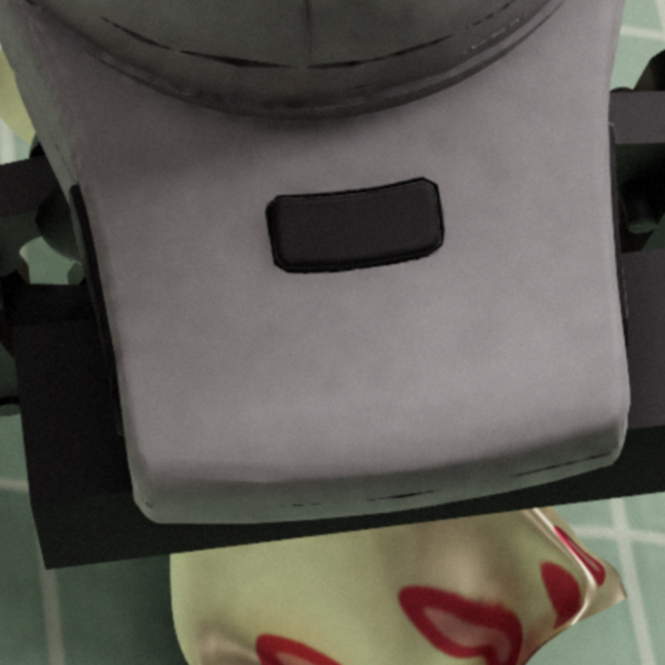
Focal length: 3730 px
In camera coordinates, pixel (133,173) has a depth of 18.3 inches.
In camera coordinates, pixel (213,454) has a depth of 18.1 inches.
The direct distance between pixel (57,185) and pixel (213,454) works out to 4.4 inches.
